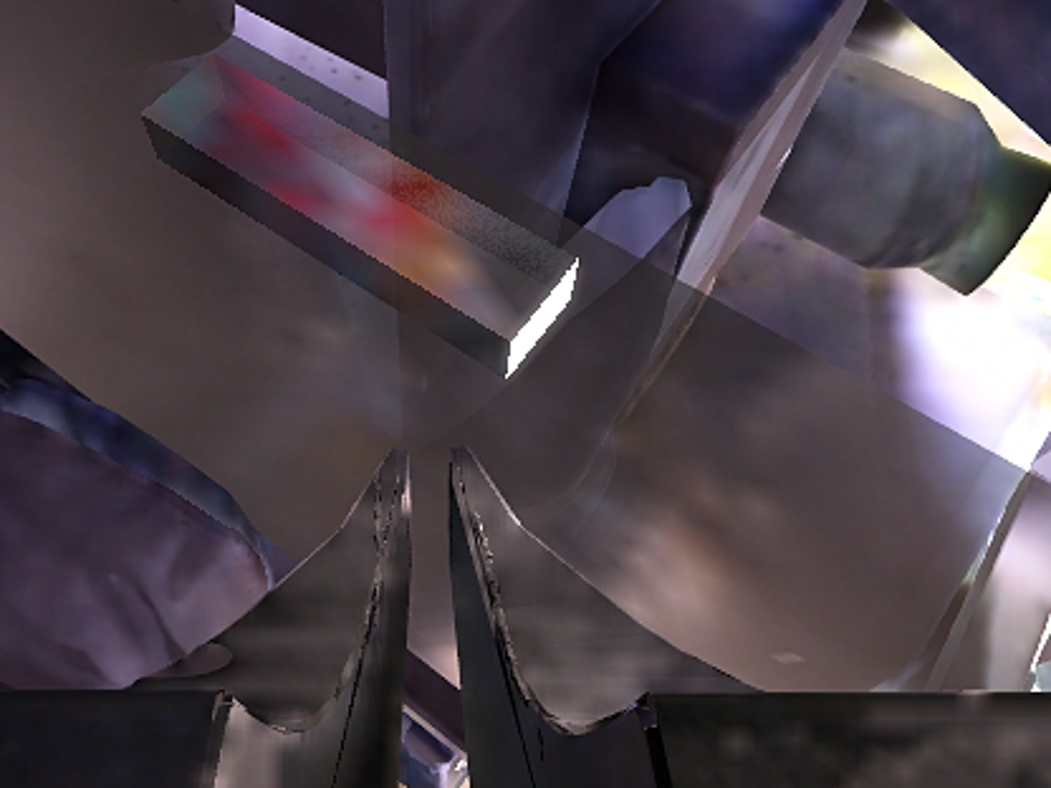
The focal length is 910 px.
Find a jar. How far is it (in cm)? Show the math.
Pixel: (872, 147)
Opposite edges: (871, 269), (957, 96)
Size in the image = √((957 - 871)² + (269 - 96)²) = 193 px
Real size ≈ 8.8 cm
Depth = focal length × real size / size in the image = 910 × 8.8 / 193 = 41.5 cm
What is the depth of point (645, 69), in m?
0.28
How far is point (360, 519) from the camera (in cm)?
11.0
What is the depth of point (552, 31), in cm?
24.1
